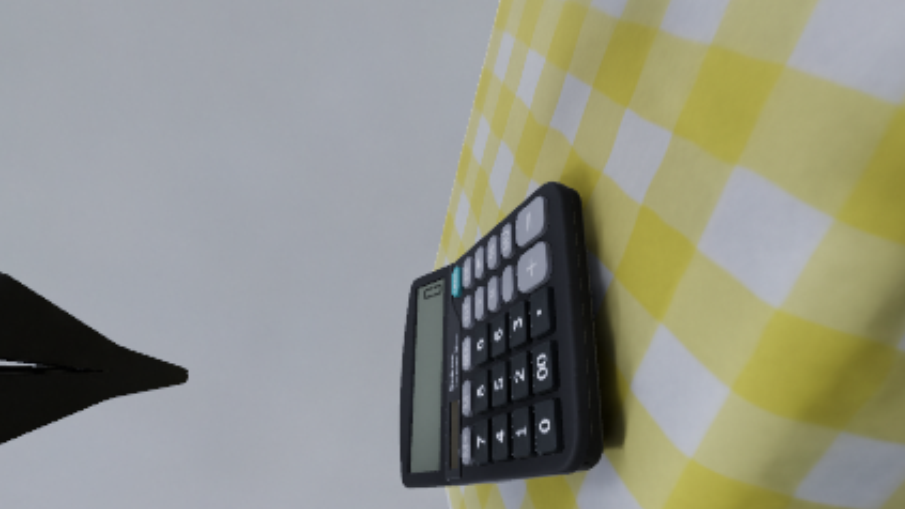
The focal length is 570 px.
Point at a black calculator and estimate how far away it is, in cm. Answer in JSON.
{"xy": [501, 409], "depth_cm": 24.2}
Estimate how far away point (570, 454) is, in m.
0.194
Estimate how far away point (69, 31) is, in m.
0.623
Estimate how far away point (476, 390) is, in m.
0.260
